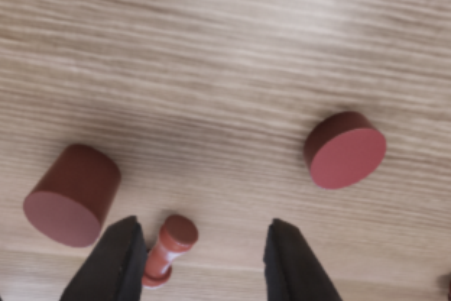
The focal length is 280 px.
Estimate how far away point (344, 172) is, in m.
0.145
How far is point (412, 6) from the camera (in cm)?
11.3
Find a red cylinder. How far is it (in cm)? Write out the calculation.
Location: (62, 214)
Opposite edges: (49, 237), (103, 155)
Size in pixels = √((103 - 49)² + (237 - 155)²) = 98 px
Real size ≈ 5.0 cm
Depth = focal length · real size / size in pixels = 280 · 5.0 / 98 = 14.3 cm
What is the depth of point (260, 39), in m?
0.120
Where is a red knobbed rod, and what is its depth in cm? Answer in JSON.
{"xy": [177, 236], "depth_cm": 17.0}
